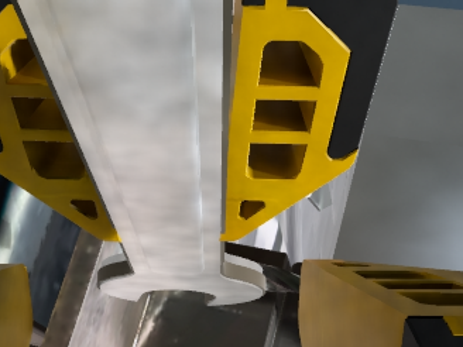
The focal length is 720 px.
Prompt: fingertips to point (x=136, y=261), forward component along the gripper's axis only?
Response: 4.9cm

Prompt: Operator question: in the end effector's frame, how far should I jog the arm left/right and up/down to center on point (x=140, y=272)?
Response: left by 1.2cm, down by 2.6cm

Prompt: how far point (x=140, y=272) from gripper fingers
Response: 6.6cm

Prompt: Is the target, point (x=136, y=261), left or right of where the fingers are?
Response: left

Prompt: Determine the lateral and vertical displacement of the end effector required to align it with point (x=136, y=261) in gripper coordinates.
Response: left by 1.1cm, down by 1.7cm

